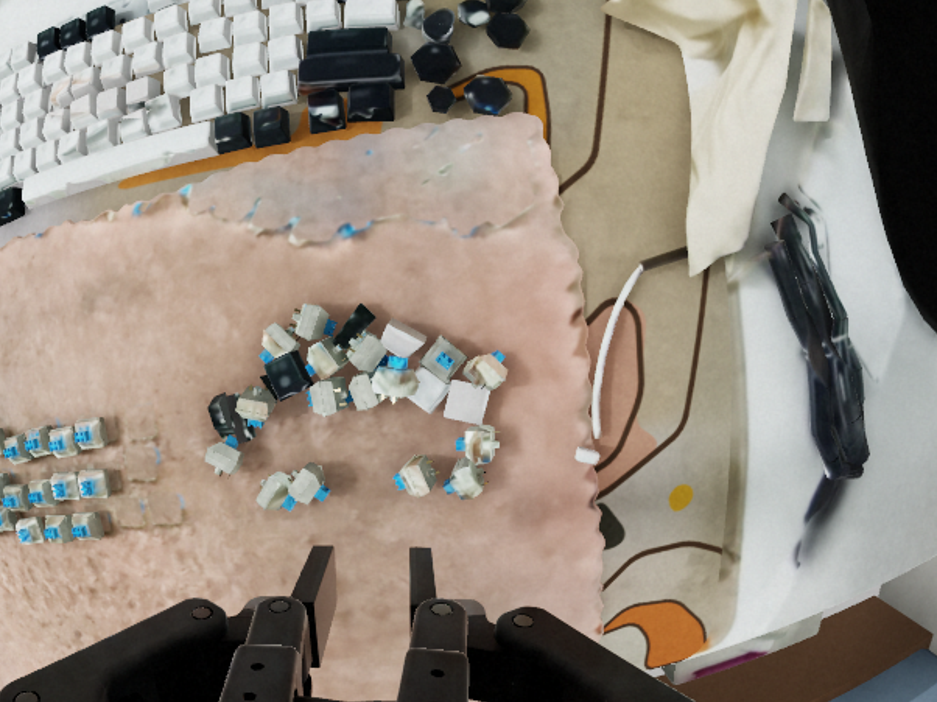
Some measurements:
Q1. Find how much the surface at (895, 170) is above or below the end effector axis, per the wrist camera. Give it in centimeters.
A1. Up 16.8 cm.

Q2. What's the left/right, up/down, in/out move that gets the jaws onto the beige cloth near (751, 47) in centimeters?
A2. Right 14.5 cm, up 19.6 cm and forward 0.8 cm.

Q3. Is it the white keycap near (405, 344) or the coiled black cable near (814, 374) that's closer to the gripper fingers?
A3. The white keycap.

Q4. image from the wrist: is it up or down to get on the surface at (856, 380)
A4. Up.

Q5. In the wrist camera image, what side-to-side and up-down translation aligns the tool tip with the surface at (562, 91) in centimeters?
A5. Right 8.3 cm and up 19.3 cm.

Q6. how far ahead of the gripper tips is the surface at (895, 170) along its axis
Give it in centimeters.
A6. 2.0 cm.

